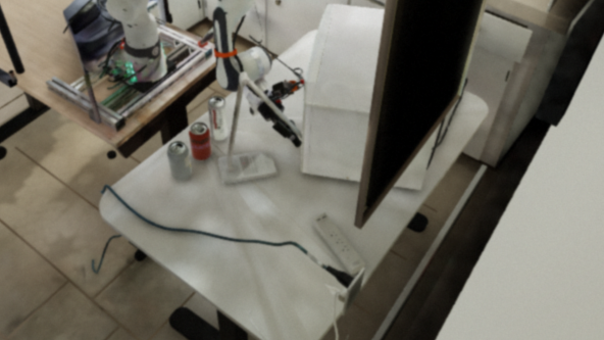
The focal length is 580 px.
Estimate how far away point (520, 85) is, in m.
2.442
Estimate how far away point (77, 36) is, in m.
2.098
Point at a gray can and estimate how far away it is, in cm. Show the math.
Position in the image: (185, 172)
Opposite edges: (176, 141), (182, 179)
Apparent size = sqrt((182 - 176)^2 + (179 - 141)^2) = 38 px
Actual size: about 12.5 cm
Depth = focal length * actual size / apparent size = 580 * 12.5 / 38 = 190.8 cm
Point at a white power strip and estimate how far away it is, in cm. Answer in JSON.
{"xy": [348, 259], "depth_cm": 160.3}
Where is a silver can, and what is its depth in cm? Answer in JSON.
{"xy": [219, 118], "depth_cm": 188.4}
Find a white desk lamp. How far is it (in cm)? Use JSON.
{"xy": [243, 172], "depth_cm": 184.0}
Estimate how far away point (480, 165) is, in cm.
290.2
